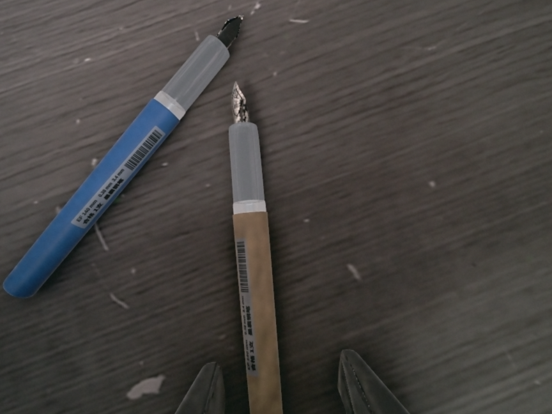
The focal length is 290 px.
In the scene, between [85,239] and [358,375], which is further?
[85,239]

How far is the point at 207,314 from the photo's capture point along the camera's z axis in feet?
0.34

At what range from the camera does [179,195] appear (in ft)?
0.35

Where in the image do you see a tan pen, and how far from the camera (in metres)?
[258,243], 0.094 metres

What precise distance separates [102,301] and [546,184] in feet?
0.54

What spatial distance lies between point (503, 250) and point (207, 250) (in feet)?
0.34

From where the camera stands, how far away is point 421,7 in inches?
4.59

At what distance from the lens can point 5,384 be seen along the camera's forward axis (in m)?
0.10

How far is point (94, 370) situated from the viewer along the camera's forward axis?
9.9 centimetres

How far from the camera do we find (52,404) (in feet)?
0.32

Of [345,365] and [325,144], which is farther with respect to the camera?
[325,144]

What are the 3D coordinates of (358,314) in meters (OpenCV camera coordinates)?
(0.028, 0.037, 0.104)

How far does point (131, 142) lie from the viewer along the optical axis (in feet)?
0.32

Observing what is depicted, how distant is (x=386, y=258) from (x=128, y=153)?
0.10m

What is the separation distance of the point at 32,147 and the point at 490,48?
179 mm

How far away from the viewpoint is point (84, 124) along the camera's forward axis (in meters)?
0.11

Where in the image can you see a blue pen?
(110, 184)

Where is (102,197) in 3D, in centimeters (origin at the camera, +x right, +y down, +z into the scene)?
(-5.9, -0.3, 9.7)

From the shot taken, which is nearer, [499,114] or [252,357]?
[252,357]
